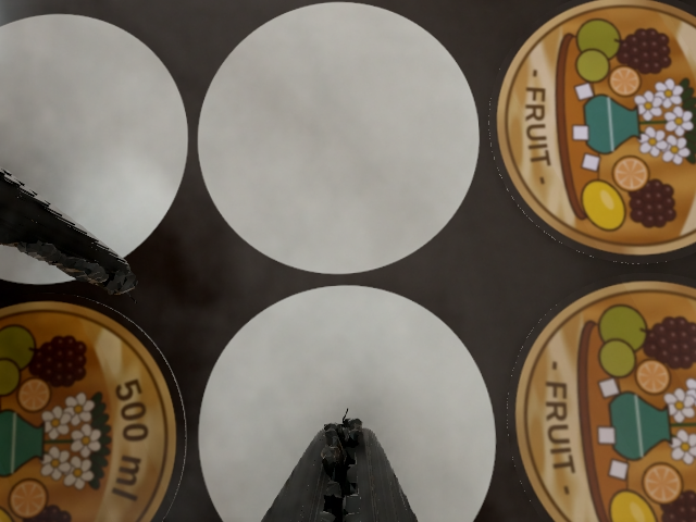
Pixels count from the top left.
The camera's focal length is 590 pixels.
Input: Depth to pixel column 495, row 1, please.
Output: 13.6 cm, roughly.
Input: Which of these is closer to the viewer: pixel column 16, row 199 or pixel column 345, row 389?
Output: Pixel column 16, row 199 is nearer the lens.
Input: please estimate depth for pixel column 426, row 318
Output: I'd say 12.8 cm.
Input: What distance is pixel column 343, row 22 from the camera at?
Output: Roughly 13.6 cm from the viewpoint.
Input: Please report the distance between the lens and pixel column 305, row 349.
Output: The depth is 12.7 cm.
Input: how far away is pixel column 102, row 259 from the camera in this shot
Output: Roughly 8.8 cm.
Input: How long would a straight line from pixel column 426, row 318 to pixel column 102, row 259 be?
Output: 6.8 cm or so.
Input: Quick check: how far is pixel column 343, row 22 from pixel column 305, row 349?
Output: Around 7.5 cm.
